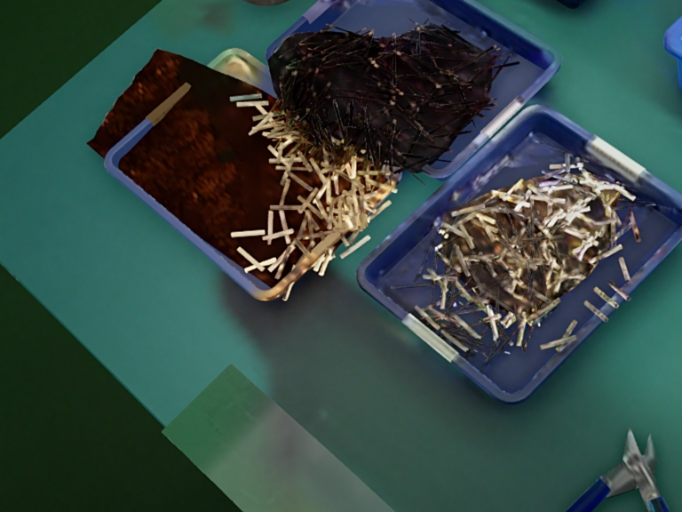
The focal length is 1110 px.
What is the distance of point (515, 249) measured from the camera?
33.27 inches

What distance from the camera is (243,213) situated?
901mm

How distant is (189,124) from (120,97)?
8.0cm

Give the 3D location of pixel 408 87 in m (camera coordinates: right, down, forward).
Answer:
(0.056, -0.141, 0.925)

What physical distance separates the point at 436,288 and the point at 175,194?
0.24 meters

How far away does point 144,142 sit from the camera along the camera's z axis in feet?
3.16

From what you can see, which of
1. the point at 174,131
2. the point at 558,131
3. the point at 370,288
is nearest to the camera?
the point at 370,288

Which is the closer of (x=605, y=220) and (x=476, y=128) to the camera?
(x=605, y=220)

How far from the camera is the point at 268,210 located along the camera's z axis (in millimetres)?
895

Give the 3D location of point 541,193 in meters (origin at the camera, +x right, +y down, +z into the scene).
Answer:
(0.157, -0.049, 0.867)

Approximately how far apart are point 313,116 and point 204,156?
10.0 centimetres

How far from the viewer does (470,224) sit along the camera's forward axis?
2.868 feet

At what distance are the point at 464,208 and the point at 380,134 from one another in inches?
3.58

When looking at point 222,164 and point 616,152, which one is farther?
point 222,164

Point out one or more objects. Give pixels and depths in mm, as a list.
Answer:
- blue pliers (605,486): 757 mm

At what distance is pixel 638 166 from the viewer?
858 millimetres

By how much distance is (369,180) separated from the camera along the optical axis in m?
0.89

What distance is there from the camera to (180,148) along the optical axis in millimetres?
948
